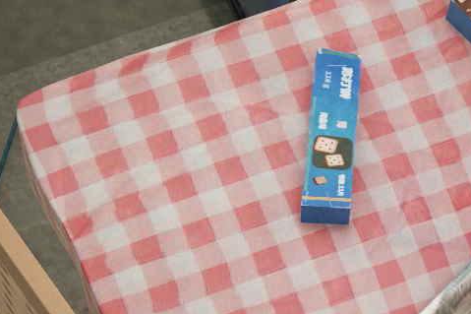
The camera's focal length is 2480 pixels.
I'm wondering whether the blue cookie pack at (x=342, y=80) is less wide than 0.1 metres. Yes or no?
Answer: yes
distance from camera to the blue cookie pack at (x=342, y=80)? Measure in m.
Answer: 2.87
